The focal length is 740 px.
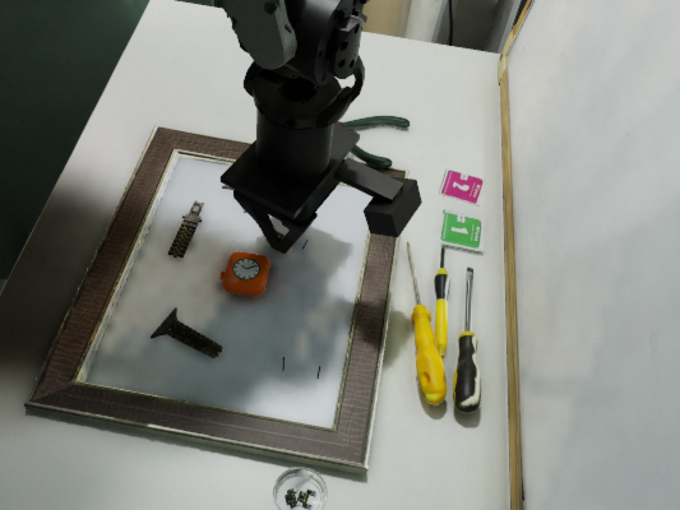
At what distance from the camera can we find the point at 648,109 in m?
0.469

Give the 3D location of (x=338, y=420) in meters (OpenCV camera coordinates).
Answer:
(-0.001, 0.124, 0.555)

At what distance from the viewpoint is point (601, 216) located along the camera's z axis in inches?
19.75

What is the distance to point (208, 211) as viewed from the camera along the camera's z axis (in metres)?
0.676

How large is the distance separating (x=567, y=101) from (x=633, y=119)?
0.450 ft

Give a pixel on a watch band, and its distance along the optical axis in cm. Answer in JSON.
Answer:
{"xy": [183, 329], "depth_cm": 59.5}

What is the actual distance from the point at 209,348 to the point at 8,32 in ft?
2.179

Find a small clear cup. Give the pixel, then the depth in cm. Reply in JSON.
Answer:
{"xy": [294, 476], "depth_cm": 53.3}

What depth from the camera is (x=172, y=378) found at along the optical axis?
57.1 cm

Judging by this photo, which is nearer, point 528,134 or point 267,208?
point 267,208

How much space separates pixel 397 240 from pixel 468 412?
0.172m

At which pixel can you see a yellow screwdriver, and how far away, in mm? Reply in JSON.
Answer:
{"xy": [436, 388], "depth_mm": 569}

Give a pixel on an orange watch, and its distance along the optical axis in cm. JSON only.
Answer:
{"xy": [251, 276], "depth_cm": 62.1}

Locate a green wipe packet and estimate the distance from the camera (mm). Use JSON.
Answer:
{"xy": [468, 228], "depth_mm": 697}

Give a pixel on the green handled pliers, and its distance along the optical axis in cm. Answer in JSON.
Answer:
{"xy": [396, 121], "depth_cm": 77.4}

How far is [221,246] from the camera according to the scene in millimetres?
652

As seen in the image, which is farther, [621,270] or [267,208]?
[267,208]

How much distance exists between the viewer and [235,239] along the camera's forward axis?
65.9cm

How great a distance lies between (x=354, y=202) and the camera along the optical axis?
698mm

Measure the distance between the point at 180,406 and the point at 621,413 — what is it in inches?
12.18

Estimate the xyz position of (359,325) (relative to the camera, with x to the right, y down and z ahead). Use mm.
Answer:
(16, 58, 609)

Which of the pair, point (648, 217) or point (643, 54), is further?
point (643, 54)

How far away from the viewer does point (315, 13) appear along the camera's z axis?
448 millimetres
